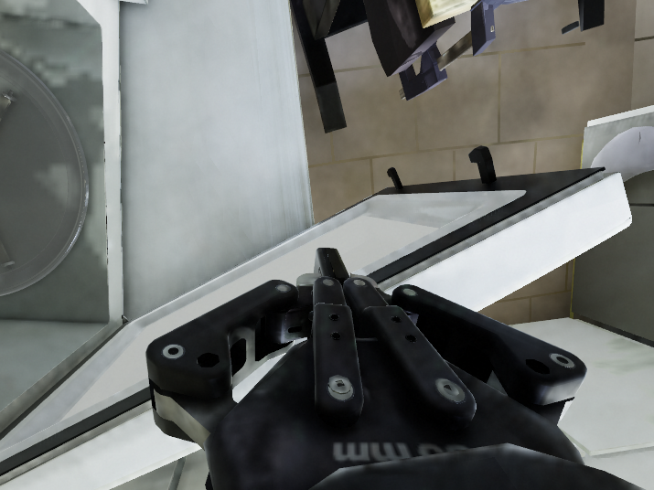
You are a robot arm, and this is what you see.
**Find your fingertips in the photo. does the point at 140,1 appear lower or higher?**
higher

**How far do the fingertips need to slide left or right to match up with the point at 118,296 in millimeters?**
left by 242 millimeters

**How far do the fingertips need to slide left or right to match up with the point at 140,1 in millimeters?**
left by 182 millimeters

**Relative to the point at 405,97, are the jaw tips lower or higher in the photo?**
lower

